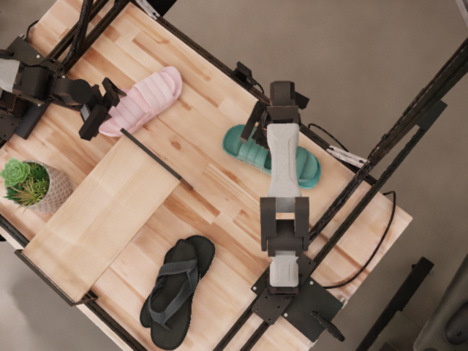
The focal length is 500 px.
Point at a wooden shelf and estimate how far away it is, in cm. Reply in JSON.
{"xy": [138, 191], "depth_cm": 125.5}
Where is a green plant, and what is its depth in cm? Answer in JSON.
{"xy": [30, 186], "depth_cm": 129.9}
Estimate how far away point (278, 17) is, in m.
2.337
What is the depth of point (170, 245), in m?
1.373
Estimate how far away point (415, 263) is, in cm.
209.2
